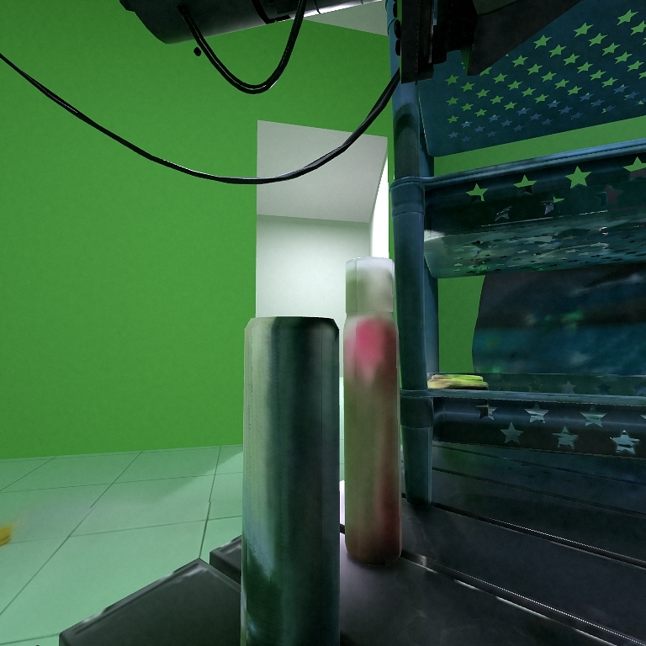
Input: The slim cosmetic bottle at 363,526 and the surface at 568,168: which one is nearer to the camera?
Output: The slim cosmetic bottle at 363,526.
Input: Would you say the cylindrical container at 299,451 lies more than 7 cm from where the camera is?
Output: Yes.
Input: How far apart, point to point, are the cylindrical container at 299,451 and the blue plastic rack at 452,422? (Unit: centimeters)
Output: About 16.1 cm.
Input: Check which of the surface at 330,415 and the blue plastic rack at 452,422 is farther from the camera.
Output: The blue plastic rack at 452,422.
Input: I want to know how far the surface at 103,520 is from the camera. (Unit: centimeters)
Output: About 120.7 cm.
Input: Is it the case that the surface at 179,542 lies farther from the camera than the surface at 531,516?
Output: Yes.
